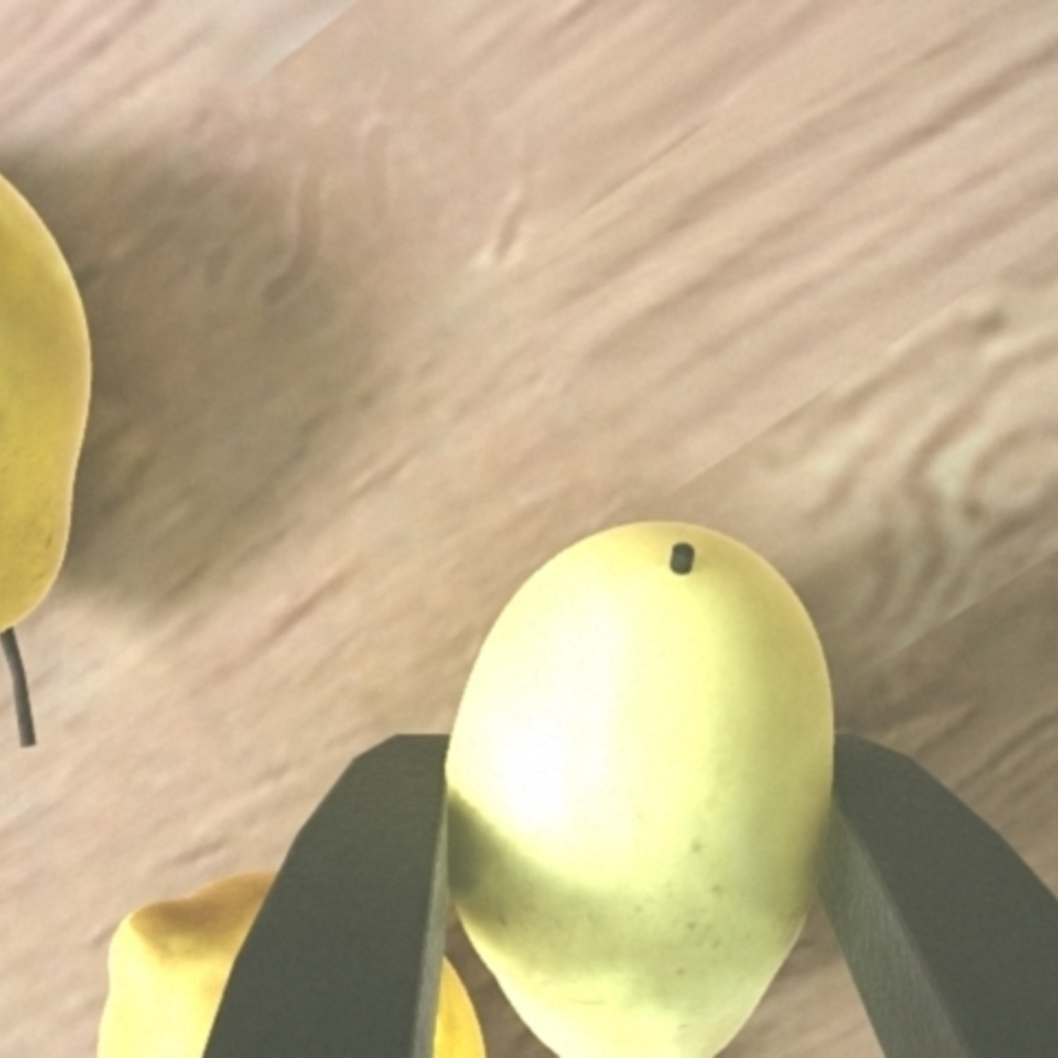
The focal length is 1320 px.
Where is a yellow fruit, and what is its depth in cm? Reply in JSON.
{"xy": [563, 785], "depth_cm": 17.0}
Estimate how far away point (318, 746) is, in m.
0.257
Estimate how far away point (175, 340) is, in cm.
23.7
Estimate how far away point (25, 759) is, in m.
0.258
